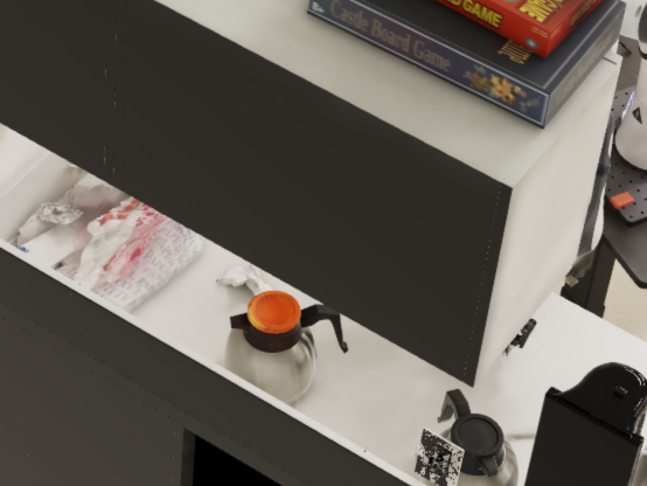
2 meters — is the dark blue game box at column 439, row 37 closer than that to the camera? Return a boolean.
False
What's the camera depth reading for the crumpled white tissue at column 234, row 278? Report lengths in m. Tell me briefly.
Approximately 4.50 meters.
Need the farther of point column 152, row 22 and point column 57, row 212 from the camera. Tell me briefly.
Point column 57, row 212.
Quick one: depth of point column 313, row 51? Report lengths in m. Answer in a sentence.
It's roughly 3.60 meters from the lens.
